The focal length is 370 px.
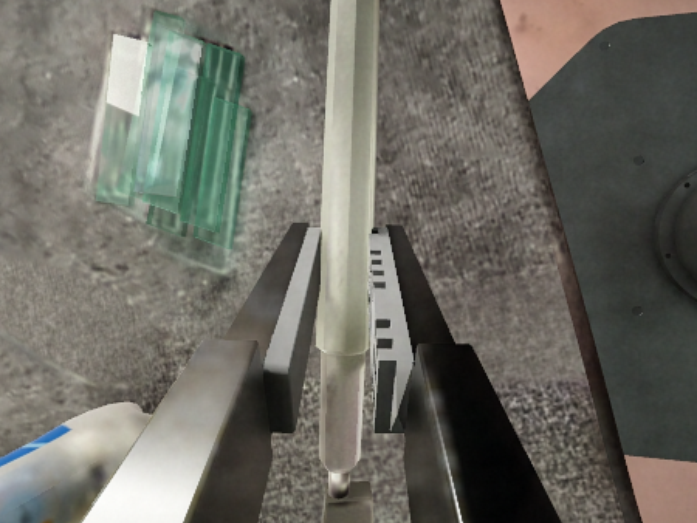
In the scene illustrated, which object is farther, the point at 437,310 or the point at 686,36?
the point at 686,36

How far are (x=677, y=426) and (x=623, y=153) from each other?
355 mm

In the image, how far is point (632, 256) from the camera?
468mm

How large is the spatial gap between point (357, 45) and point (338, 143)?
2.0 centimetres

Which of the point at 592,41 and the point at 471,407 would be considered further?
the point at 592,41

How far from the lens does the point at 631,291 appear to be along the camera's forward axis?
1.532 feet

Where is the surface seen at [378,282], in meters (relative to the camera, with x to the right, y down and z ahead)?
(0.005, 0.003, 0.057)

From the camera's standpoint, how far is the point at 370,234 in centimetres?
7.5

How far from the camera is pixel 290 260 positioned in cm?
6.4

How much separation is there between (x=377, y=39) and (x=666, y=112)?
1.891 ft

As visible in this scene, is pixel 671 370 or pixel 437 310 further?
pixel 671 370

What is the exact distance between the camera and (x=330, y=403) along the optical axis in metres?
0.07

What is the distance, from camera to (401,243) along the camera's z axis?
0.07 metres

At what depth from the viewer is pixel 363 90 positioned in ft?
0.25

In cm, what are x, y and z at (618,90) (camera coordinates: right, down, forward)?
(35.6, -22.5, 47.9)

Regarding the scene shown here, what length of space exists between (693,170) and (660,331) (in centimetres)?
20.8

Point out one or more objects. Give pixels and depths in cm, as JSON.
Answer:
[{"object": "glass cutter", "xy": [339, 218], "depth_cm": 7.4}, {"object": "glass strip", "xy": [130, 110], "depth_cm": 22.5}]

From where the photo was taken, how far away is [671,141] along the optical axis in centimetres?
46.3
